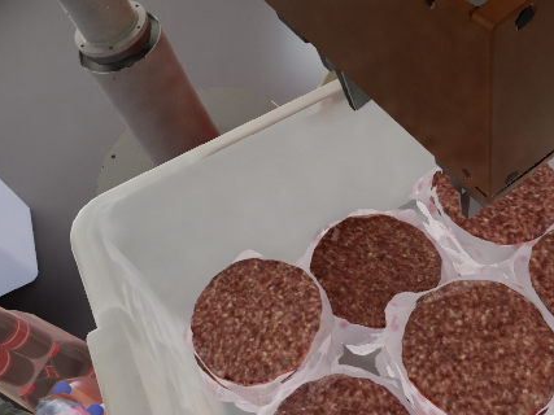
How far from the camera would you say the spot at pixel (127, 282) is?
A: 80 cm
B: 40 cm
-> B
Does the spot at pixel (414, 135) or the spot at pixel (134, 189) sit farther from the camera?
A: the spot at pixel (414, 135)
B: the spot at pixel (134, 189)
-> B
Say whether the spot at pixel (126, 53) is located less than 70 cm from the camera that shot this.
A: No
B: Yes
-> A
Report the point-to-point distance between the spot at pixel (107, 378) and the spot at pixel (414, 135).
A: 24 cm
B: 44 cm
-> A
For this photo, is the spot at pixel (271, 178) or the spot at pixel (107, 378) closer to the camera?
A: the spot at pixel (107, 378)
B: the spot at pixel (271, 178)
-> A
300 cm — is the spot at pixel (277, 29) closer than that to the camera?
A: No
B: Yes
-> B
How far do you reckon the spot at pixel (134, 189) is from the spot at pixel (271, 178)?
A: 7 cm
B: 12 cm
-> B
